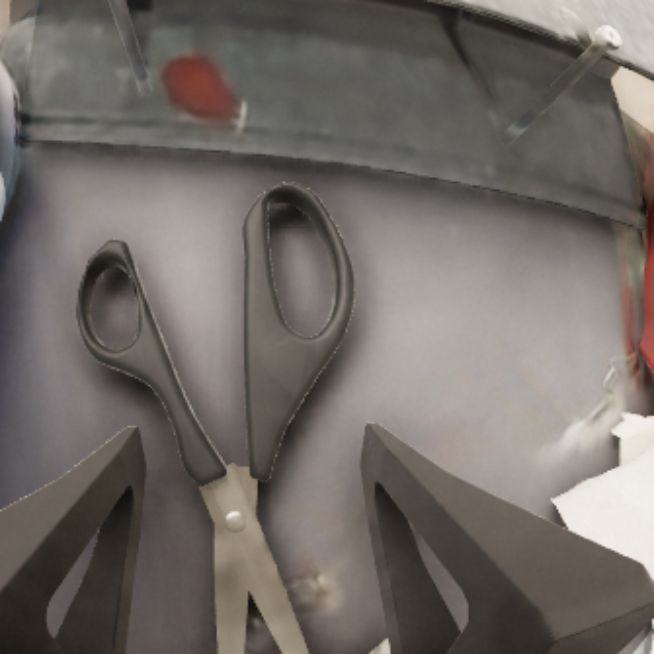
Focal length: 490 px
Tell me the sideways offset of the black handled scissors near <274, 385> relative to the end effector. (in centimetres)
Answer: Right 0.6 cm
Tell me the sideways offset of the grey case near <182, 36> relative to the end effector.
(A) right 2.4 cm (B) left 2.4 cm
Answer: B
Tell me the sideways offset of pixel <139, 180> relative to the end effector.
(A) left 3.4 cm (B) right 3.4 cm
Answer: A
Tell me the sideways offset of pixel <610, 12> relative to the end effector.
(A) right 11.2 cm (B) left 11.2 cm
Answer: A
Along the tool's pointing axis, how far past the tip is the black handled scissors?
(A) 1.0 cm (B) 2.0 cm
Answer: A
How far must I push the gripper forward so the fingertips line up with the grey case?
(A) 4.6 cm (B) 44.9 cm (C) 21.0 cm (D) 9.8 cm
Answer: D
Need the vertical delta between the gripper's pointing axis and the black handled scissors in tool coordinates. (in centimetres)
Answer: Up 1.2 cm
